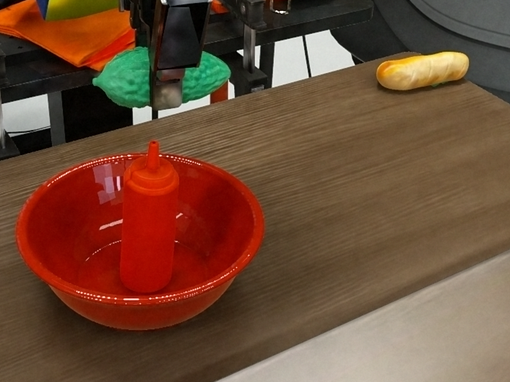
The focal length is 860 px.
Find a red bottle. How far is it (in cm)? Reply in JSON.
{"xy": [145, 245], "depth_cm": 54.6}
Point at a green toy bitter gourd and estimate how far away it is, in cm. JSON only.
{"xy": [126, 79], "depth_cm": 57.5}
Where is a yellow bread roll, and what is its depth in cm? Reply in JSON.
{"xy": [404, 79], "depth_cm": 83.2}
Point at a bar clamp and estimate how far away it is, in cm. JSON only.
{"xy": [3, 146], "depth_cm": 77.1}
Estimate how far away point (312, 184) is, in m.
0.695
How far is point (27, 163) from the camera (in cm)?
70.6
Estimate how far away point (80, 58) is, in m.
0.792
